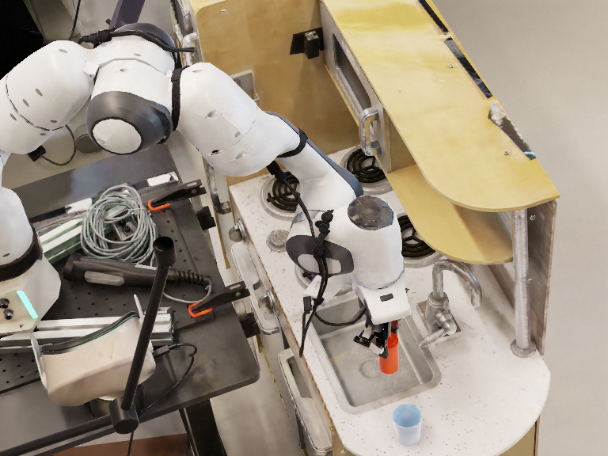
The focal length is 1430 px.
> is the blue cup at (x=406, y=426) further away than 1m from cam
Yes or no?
Yes.
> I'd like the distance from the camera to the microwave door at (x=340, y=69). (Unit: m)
2.64
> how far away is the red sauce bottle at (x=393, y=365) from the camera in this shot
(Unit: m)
2.45
